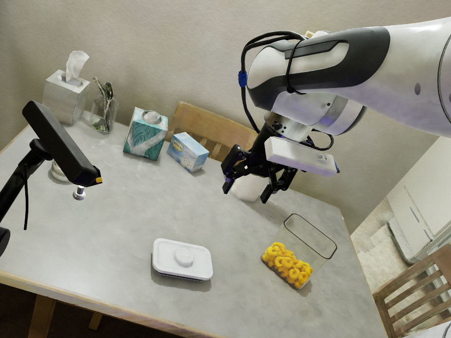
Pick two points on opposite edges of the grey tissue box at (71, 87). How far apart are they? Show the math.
Real span ≈ 14.6 cm
Edge pixels: (45, 81), (88, 91)
Span in pixels = √((88 − 45)² + (91 − 81)²) = 44 px
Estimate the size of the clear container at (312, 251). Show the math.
Real span ≈ 17.7 cm
Edge pixels: (278, 275), (317, 228)
Span in pixels = √((317 − 278)² + (275 − 228)²) = 61 px
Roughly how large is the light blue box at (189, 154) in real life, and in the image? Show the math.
Real span ≈ 14.9 cm
Edge pixels: (171, 139), (203, 165)
Span in pixels = √((203 − 171)² + (165 − 139)²) = 41 px
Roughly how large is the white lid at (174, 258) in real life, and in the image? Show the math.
Real span ≈ 16.1 cm
Edge pixels: (152, 254), (212, 265)
Span in pixels = √((212 − 152)² + (265 − 254)²) = 61 px
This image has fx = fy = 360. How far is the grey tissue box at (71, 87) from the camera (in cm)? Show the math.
Depth = focal length × real span ÷ span in pixels = 360 × 14.6 ÷ 44 = 119.5 cm
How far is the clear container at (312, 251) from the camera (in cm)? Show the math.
Depth = focal length × real span ÷ span in pixels = 360 × 17.7 ÷ 61 = 104.5 cm
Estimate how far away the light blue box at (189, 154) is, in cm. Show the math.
Depth = focal length × real span ÷ span in pixels = 360 × 14.9 ÷ 41 = 130.8 cm
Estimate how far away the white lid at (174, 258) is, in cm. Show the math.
Depth = focal length × real span ÷ span in pixels = 360 × 16.1 ÷ 61 = 95.0 cm
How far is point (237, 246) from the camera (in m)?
1.095
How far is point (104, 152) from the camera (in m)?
1.194
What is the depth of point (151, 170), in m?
1.217
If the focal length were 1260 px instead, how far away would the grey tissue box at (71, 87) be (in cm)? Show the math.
Depth = focal length × real span ÷ span in pixels = 1260 × 14.6 ÷ 44 = 418.1 cm
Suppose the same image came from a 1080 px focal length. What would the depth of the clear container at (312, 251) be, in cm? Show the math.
Depth = focal length × real span ÷ span in pixels = 1080 × 17.7 ÷ 61 = 313.4 cm
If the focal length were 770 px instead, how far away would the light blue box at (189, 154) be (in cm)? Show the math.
Depth = focal length × real span ÷ span in pixels = 770 × 14.9 ÷ 41 = 279.8 cm
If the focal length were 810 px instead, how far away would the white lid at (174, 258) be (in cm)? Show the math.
Depth = focal length × real span ÷ span in pixels = 810 × 16.1 ÷ 61 = 213.8 cm
